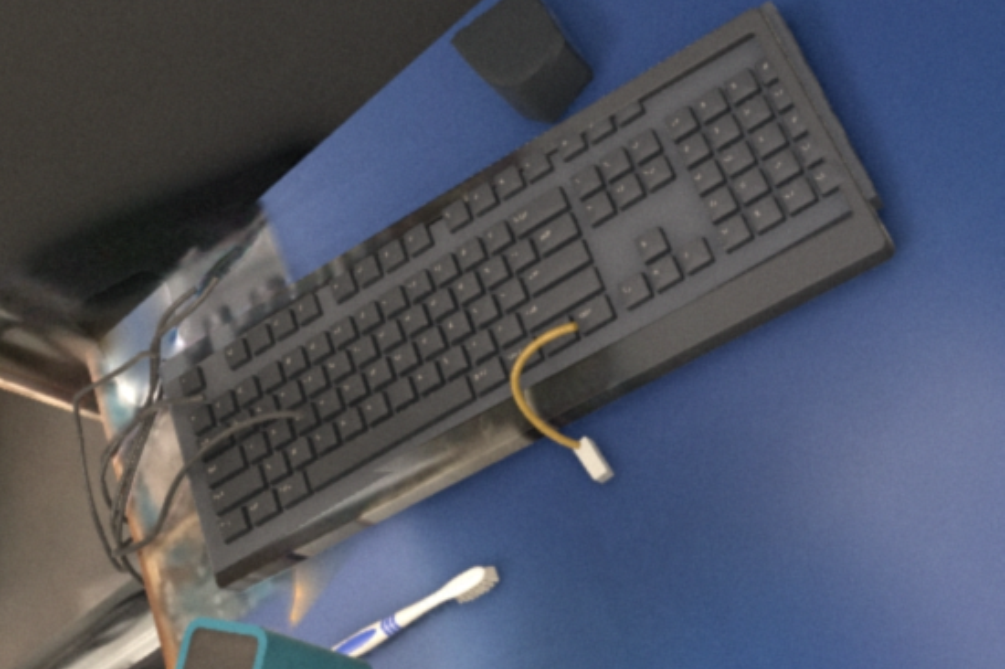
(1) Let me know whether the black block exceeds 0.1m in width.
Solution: No
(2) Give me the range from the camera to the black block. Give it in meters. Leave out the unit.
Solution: 0.834
